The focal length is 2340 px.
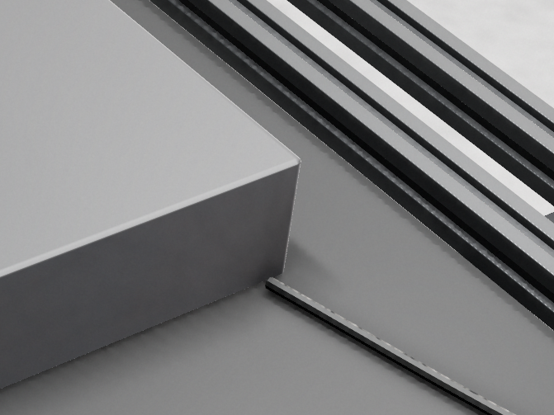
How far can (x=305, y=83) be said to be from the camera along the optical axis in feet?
4.130

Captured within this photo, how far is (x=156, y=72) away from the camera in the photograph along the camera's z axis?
3.815ft

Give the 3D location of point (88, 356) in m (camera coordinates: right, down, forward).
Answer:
(-0.088, 0.070, 1.092)

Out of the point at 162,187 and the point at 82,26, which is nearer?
the point at 162,187

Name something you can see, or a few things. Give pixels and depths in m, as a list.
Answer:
- thin black strip [413,367]: 1.105 m

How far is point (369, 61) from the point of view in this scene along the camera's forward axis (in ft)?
4.357

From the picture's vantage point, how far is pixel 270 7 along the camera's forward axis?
4.292 feet

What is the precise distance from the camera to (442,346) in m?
1.130

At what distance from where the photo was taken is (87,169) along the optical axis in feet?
3.582

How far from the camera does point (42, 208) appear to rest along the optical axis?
1.064 meters

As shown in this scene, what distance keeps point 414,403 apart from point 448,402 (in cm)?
1.7

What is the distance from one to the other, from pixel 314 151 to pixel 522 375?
0.634 ft

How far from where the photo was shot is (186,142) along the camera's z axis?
1.118 m

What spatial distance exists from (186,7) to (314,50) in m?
0.096

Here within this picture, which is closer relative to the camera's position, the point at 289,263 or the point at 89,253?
the point at 89,253

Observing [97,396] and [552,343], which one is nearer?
[97,396]

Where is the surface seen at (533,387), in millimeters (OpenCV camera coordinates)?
(122, 85, 1114)

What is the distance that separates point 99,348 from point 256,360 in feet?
0.243
